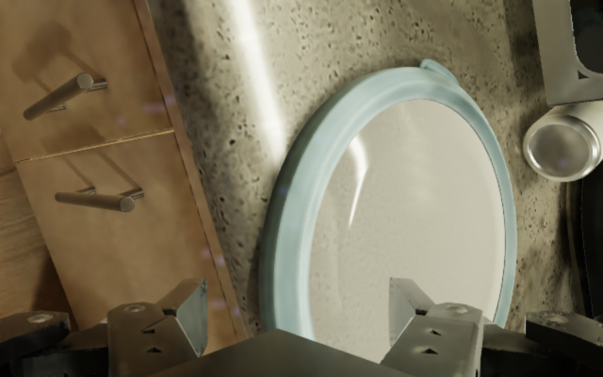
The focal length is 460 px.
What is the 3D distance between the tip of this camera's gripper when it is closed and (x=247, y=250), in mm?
66

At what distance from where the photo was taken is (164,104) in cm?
29.8

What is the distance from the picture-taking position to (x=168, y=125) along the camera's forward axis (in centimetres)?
30.3

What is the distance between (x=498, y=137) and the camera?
0.35m

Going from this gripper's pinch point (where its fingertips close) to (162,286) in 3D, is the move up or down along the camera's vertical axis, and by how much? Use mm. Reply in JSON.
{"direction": "down", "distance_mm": 50}

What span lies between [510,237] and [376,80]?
16.9cm

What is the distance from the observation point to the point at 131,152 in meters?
0.37

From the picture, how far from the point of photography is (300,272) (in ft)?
0.66

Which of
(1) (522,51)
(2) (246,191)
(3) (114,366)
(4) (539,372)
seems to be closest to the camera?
(3) (114,366)

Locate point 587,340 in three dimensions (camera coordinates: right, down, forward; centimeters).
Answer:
(5.2, 2.7, 8.3)

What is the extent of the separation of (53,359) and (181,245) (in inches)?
10.46

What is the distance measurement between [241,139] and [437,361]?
153 mm

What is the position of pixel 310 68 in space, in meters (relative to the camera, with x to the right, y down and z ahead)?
(0.004, -0.059, 0.226)

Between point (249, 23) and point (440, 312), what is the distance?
15.3cm

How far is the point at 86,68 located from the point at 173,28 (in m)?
0.23

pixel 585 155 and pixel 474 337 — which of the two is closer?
pixel 474 337

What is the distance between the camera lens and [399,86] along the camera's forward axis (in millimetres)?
243

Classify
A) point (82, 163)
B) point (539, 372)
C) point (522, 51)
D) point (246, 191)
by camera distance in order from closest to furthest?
point (539, 372) < point (246, 191) < point (522, 51) < point (82, 163)

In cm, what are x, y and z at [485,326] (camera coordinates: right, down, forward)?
(4.3, 3.2, 10.8)

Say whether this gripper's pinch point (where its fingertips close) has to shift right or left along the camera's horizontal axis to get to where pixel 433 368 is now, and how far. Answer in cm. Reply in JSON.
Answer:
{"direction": "right", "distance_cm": 1.9}

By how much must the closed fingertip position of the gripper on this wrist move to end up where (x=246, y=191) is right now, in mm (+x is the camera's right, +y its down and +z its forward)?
(-23, -38, 54)

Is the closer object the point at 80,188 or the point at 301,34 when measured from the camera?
the point at 301,34

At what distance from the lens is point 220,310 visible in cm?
34.0

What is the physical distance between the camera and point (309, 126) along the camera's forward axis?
0.719ft

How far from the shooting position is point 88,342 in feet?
0.32

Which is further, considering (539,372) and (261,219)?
(261,219)

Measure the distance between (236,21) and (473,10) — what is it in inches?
7.80
